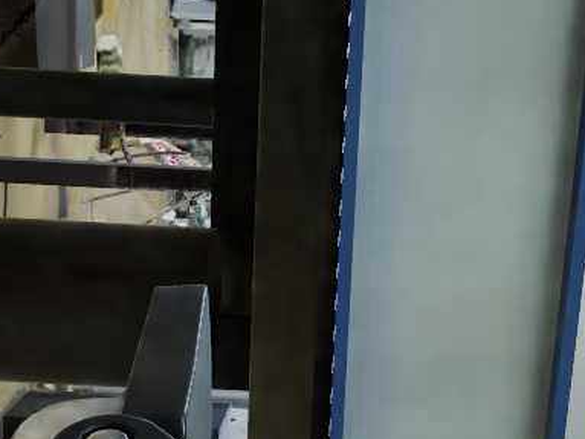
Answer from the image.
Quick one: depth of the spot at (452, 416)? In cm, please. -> about 21.3 cm
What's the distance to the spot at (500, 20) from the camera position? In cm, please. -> about 18.9 cm
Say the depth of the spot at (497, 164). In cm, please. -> about 19.7 cm
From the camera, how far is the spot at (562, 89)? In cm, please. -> about 19.2 cm
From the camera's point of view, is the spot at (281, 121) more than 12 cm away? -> yep
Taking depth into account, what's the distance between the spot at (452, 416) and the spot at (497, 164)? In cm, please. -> about 5.0 cm
